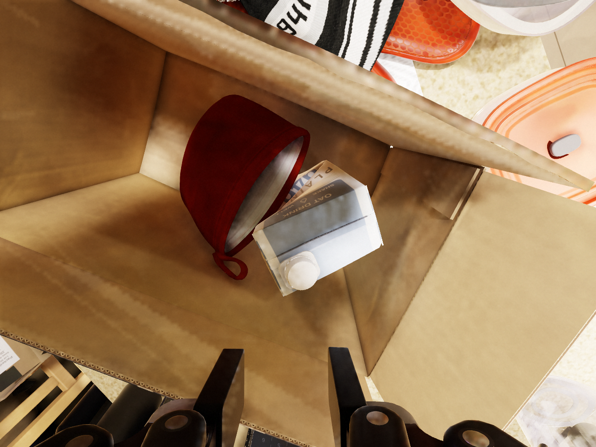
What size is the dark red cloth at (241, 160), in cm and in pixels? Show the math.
Physical size ~ 13.5 cm
Endpoints: (202, 235), (268, 109)
Size in pixels = sqrt((268 - 202)**2 + (235 - 109)**2) = 142 px
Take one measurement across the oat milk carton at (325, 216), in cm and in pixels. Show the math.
Physical size ~ 9.4 cm
Endpoints: (260, 251), (369, 194)
Size in pixels = sqrt((369 - 260)**2 + (251 - 194)**2) = 123 px
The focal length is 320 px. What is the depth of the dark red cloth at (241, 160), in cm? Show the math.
Distance = focal length * physical size / size in pixels = 320 * 13.5 / 142 = 30.4 cm
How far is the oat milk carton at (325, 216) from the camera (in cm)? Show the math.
Distance = focal length * physical size / size in pixels = 320 * 9.4 / 123 = 24.5 cm
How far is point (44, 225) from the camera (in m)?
0.252
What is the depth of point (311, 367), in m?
0.222
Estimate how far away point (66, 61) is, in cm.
25.2
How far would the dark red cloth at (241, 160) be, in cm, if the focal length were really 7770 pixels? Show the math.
Distance = focal length * physical size / size in pixels = 7770 * 13.5 / 142 = 738.7 cm
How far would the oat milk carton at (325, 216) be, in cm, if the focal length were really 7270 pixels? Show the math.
Distance = focal length * physical size / size in pixels = 7270 * 9.4 / 123 = 555.6 cm
